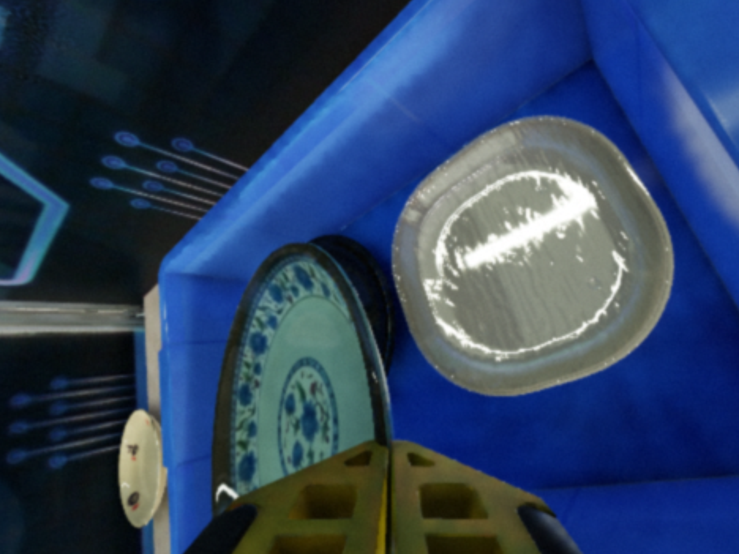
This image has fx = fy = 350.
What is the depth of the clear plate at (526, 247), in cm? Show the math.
True size ~ 14.3 cm
Opposite edges: (406, 319), (651, 197)
Apparent size = sqrt((651 - 406)**2 + (319 - 197)**2) = 274 px
Distance = focal length * true size / apparent size = 350 * 14.3 / 274 = 18.3 cm
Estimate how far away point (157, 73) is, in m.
0.275
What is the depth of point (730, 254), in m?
0.127
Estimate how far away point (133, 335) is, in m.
0.629
